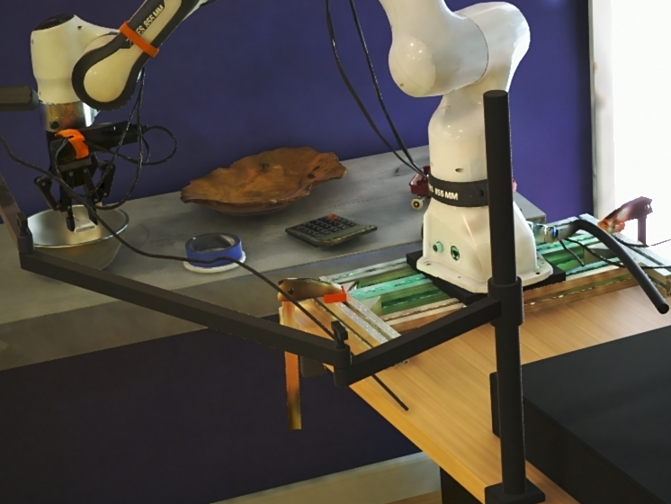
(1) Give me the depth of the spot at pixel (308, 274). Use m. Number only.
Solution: 3.44
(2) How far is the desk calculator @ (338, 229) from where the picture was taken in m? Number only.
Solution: 3.51
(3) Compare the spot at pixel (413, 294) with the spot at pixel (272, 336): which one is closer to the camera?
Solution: spot at pixel (272, 336)
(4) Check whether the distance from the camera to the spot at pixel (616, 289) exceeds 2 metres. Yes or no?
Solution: Yes.
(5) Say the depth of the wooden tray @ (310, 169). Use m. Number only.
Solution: 3.76
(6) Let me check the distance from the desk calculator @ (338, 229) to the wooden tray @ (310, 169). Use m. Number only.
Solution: 0.28
